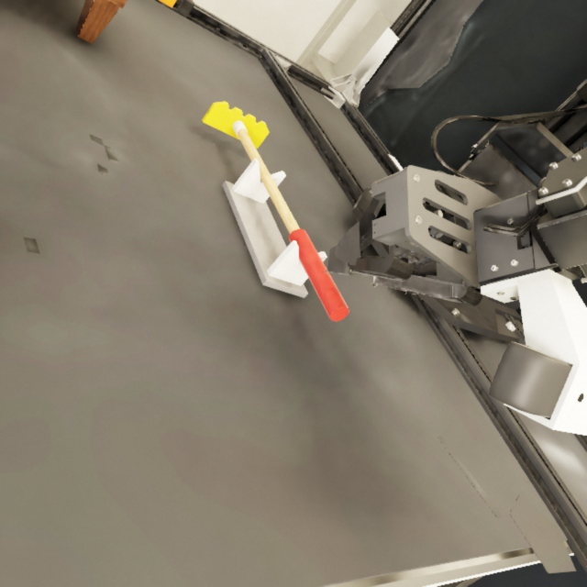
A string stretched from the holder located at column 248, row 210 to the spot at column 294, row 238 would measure 0.072 m.
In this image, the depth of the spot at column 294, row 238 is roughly 0.511 m.
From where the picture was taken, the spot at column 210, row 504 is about 0.324 m away.
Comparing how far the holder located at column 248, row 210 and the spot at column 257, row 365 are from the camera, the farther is the holder located at column 248, row 210.
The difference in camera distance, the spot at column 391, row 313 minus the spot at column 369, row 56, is -0.413 m.
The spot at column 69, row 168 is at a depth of 0.448 m.
